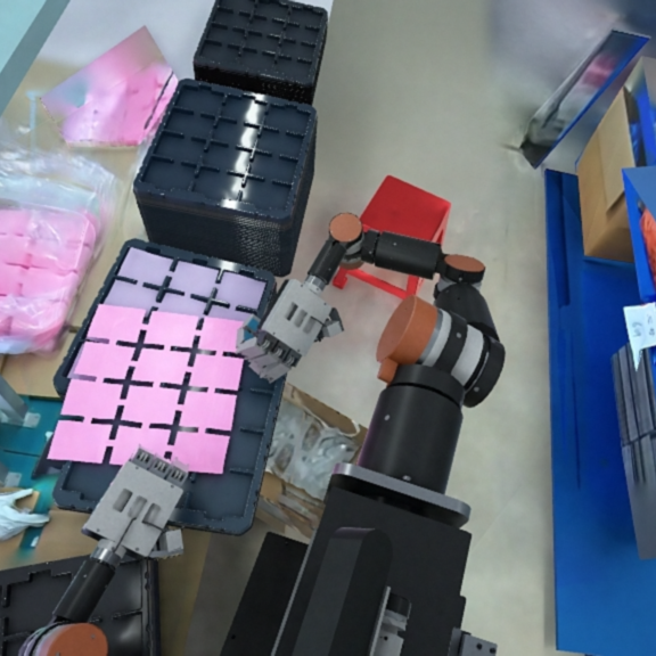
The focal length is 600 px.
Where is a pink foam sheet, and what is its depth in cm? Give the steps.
Position in the image: (210, 374)
Endpoints: (70, 380), (235, 400)
Apparent span = √((235 - 70)² + (400 - 380)²) = 166 px
True span ≈ 31.0 cm
Distance = focal length × true span / apparent span = 600 × 31.0 / 166 = 112.0 cm
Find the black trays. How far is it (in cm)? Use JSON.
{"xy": [234, 252], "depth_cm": 144.8}
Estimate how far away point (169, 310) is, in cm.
128.9
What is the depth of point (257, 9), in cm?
190.2
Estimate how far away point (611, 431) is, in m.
2.26
